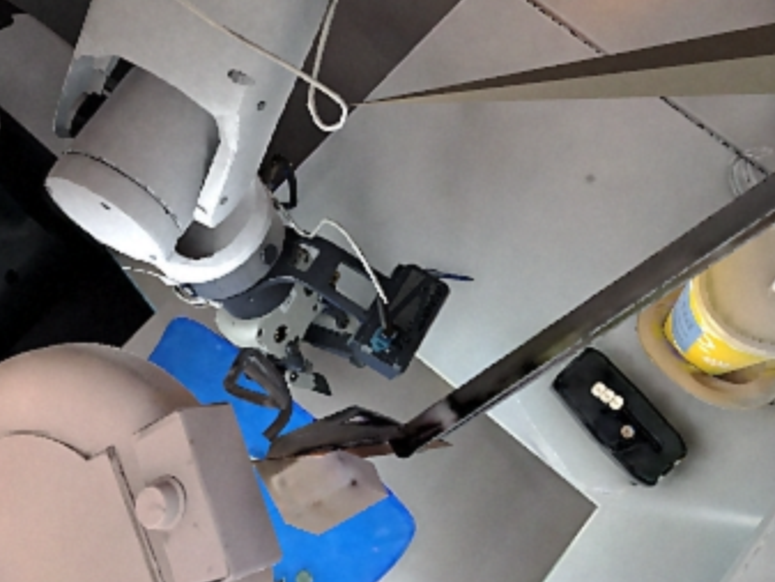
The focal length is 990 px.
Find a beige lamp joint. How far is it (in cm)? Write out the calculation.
Pixel: (307, 479)
Endpoints: (275, 503), (358, 457)
Apparent size = √((358 − 275)² + (503 − 457)²) = 95 px
Real size ≈ 3.9 cm
Distance = focal length × real size / apparent size = 990 × 3.9 / 95 = 40.6 cm
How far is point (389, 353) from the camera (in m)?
0.601
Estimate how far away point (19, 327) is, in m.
1.439
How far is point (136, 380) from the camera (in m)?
0.426
